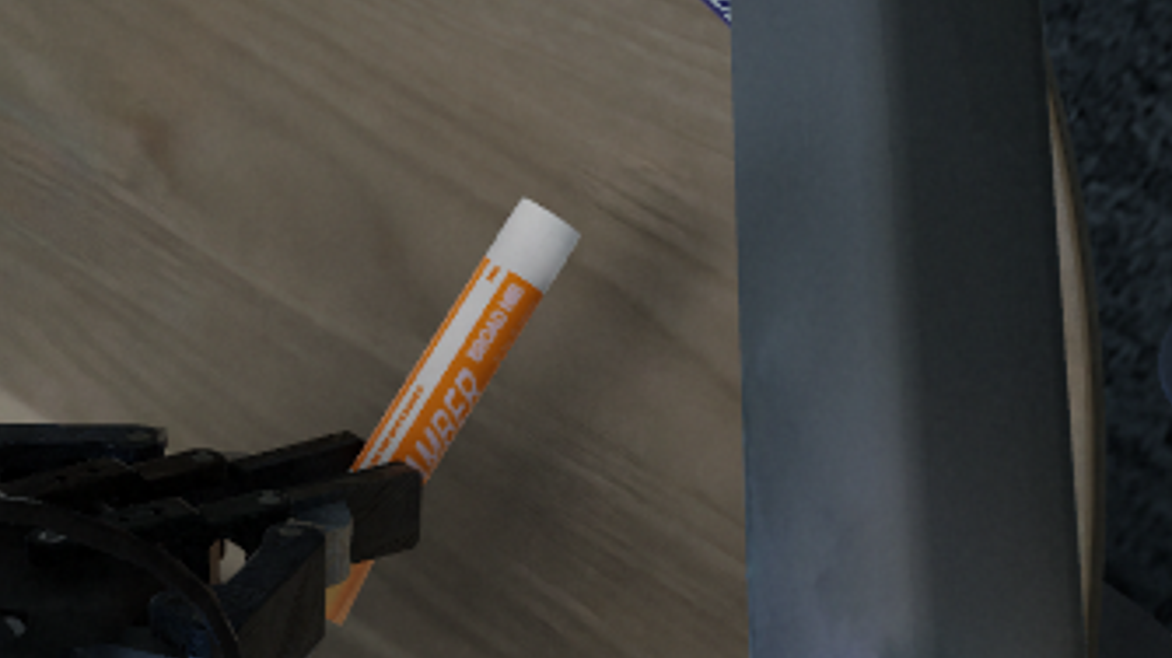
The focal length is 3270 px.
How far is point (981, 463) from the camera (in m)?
0.408
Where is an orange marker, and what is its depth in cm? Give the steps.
Position in the image: (463, 344)
Opposite edges: (399, 458), (553, 213)
Span in pixels = sqrt((553 - 399)**2 + (458 - 213)**2) = 289 px
True span ~ 7.2 cm
Depth = focal length * true span / span in pixels = 3270 * 7.2 / 289 = 81.5 cm
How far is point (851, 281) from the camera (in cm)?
41.5
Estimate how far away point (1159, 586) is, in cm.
159.6
